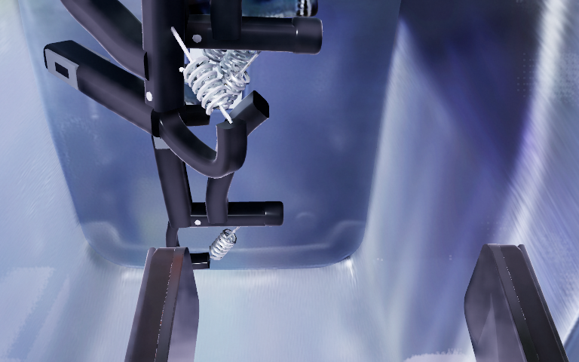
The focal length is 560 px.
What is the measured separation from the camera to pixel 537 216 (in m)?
0.19

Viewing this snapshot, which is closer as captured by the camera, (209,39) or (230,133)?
(230,133)

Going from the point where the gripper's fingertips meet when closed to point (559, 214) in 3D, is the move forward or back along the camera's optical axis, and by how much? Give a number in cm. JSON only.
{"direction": "forward", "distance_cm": 6.3}

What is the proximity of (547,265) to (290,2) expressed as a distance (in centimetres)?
16.9

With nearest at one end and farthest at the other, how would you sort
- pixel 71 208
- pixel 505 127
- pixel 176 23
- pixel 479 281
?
pixel 479 281 < pixel 505 127 < pixel 176 23 < pixel 71 208

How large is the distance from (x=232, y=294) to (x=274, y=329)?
45mm

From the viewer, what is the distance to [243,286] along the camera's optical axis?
431 millimetres

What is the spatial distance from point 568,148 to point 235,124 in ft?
0.40

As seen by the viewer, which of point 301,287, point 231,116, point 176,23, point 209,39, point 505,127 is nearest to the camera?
point 505,127

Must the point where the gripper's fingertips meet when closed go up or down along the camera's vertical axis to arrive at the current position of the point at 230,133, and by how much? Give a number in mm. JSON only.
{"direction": "up", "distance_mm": 35}

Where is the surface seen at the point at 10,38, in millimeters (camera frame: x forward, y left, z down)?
(303, 151, -77)

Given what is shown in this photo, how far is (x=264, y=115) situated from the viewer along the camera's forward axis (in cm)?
33.4

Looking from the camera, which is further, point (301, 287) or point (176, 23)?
point (301, 287)

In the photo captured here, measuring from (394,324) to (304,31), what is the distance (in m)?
0.20

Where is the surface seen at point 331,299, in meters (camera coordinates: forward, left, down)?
(0.421, -0.032, 0.089)

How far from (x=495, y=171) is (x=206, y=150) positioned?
123mm

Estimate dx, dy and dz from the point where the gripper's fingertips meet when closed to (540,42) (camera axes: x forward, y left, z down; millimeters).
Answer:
(74, -75, -62)

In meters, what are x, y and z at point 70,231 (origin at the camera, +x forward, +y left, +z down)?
(0.392, 0.154, 0.036)

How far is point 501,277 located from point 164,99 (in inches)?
7.40

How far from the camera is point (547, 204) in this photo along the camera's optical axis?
0.18m

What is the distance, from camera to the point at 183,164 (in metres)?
0.36

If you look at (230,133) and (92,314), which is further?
(92,314)

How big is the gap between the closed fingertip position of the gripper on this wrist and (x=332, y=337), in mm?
302

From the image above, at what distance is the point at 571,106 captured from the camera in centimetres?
16.9

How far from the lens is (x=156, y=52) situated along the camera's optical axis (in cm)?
23.7

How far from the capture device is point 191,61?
233mm

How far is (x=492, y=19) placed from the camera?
21.8 cm
